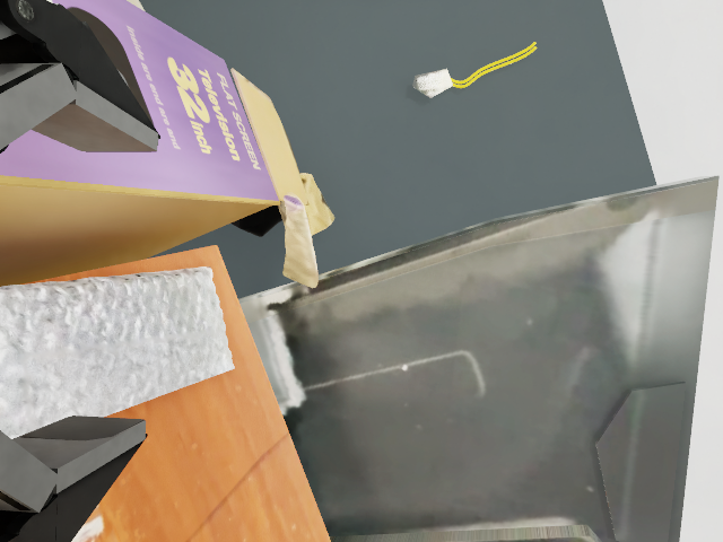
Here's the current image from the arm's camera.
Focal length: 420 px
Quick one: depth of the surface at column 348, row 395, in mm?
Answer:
about 399 mm
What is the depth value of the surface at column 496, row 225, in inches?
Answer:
about 12.9 in
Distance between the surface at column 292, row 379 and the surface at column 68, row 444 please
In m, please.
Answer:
about 0.306 m
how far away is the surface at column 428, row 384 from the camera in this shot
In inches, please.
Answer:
about 14.6 in
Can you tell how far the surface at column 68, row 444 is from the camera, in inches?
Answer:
about 4.5 in
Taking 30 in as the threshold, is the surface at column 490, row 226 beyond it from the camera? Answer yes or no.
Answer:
no
